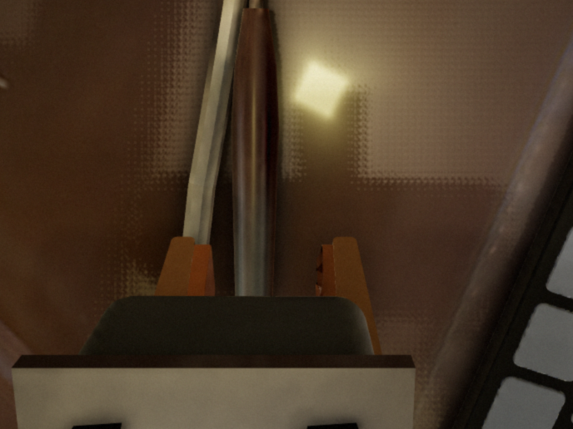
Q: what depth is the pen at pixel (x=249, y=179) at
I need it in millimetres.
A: approx. 164 mm
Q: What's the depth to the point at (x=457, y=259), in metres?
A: approx. 0.176 m
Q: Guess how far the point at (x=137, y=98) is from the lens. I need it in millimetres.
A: approx. 174 mm
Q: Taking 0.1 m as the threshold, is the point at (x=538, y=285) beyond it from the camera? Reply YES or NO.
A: YES
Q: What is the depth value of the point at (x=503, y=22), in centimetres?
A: approx. 16.3 cm
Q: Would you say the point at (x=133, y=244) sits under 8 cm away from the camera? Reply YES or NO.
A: NO
